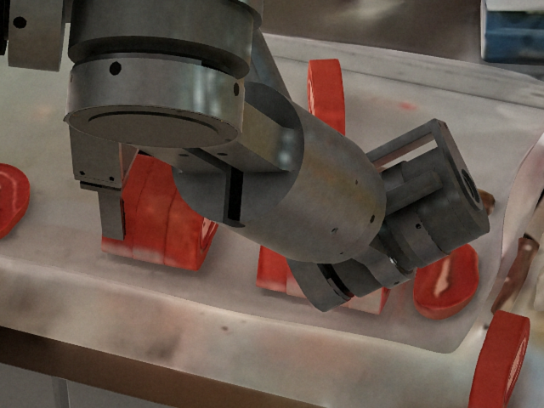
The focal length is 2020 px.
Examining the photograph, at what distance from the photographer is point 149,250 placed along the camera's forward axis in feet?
6.018

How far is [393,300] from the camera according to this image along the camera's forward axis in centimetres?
182.8

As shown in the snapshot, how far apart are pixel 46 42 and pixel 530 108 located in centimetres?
89.5

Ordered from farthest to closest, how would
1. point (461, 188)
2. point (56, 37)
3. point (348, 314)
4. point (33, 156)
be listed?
point (33, 156) → point (348, 314) → point (461, 188) → point (56, 37)

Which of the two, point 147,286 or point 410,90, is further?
point 410,90

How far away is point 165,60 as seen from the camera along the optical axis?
1.184 meters

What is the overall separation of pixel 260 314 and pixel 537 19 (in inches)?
18.30

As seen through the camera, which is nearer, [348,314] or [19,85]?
[348,314]

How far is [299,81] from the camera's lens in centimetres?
203.9

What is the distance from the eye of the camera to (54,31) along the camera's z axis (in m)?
1.200

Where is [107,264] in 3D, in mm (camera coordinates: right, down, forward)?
(-151, 56, 1857)

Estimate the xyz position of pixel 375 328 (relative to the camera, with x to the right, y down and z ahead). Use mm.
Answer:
(92, 111, 1802)

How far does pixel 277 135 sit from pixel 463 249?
1.858ft

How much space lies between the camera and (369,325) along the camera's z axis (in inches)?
71.03

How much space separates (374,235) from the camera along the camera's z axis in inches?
57.92

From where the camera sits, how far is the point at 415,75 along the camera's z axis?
2040 mm

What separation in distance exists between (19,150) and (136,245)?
20.0cm
